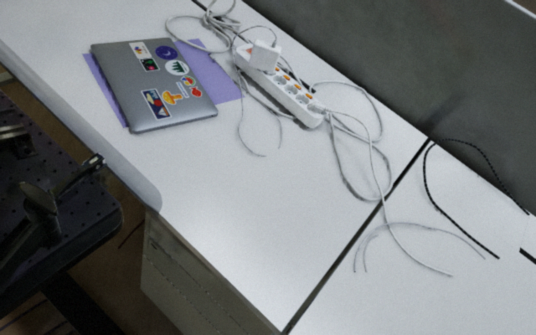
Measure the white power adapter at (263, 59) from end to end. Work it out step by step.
Real size ~ 7.4 cm
Opposite edges: (261, 70), (268, 42)
Apparent size = sqrt((268 - 261)**2 + (70 - 42)**2) = 29 px
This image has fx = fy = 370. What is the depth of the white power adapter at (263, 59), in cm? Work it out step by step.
Depth = focal length * real size / apparent size = 370 * 7.4 / 29 = 94.4 cm
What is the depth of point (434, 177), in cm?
101.6
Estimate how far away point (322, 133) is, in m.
0.991
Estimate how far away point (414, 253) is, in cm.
83.5
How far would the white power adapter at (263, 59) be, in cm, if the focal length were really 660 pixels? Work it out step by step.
Depth = focal length * real size / apparent size = 660 * 7.4 / 29 = 168.4 cm
